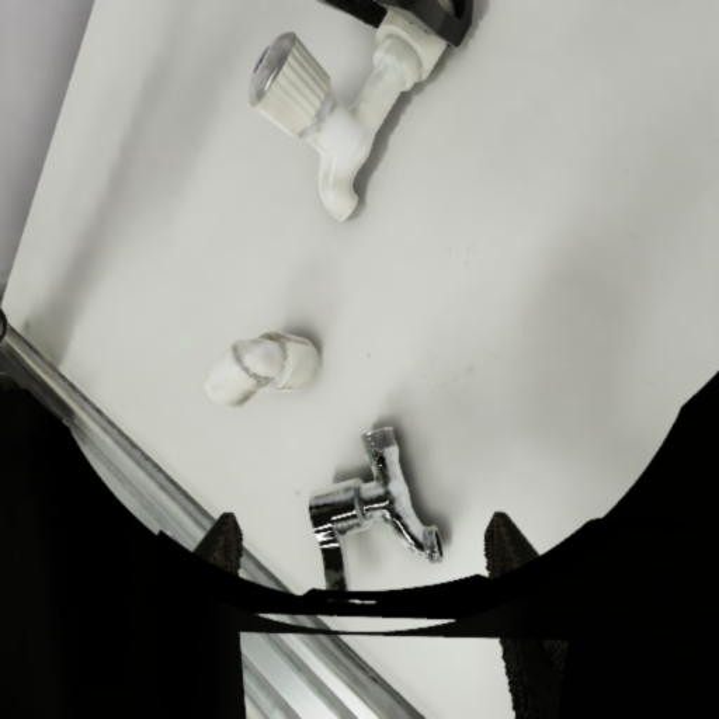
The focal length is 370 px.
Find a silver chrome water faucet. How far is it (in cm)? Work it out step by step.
Position in the image: (340, 507)
Edges: (311, 526), (409, 495)
Size in the image = √((409 - 311)² + (526 - 495)²) = 103 px
Physical size ≈ 5.8 cm
Distance = focal length × physical size / size in the image = 370 × 5.8 / 103 = 20.8 cm
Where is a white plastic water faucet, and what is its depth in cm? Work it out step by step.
Position in the image: (315, 100)
Edges: (252, 72), (376, 132)
Size in the image = √((376 - 252)² + (132 - 72)²) = 138 px
Physical size ≈ 7.2 cm
Distance = focal length × physical size / size in the image = 370 × 7.2 / 138 = 19.3 cm
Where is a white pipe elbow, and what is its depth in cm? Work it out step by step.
Position in the image: (278, 355)
Edges: (202, 384), (317, 351)
Size in the image = √((317 - 202)² + (384 - 351)²) = 120 px
Physical size ≈ 7.4 cm
Distance = focal length × physical size / size in the image = 370 × 7.4 / 120 = 22.8 cm
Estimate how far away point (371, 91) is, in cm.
21.2
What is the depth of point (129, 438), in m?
0.350
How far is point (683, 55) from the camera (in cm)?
17.5
